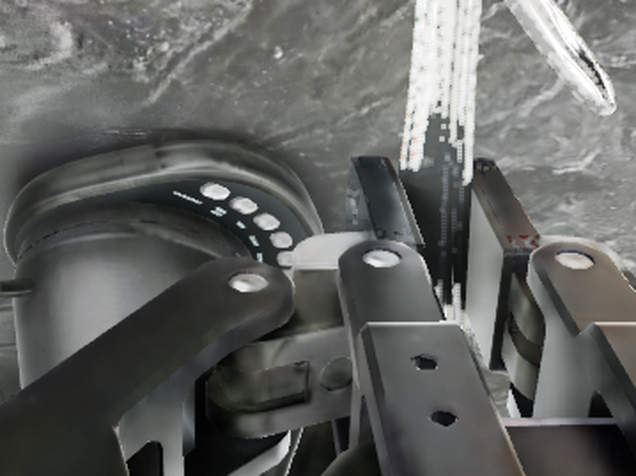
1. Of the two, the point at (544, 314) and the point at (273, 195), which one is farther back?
point at (273, 195)
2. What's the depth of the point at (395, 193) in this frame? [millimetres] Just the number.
149
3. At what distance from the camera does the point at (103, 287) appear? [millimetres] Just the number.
479
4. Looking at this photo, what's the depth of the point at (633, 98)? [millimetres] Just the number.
499
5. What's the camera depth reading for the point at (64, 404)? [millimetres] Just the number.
95
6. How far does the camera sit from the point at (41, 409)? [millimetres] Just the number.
94
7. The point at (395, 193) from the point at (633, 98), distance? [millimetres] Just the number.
390
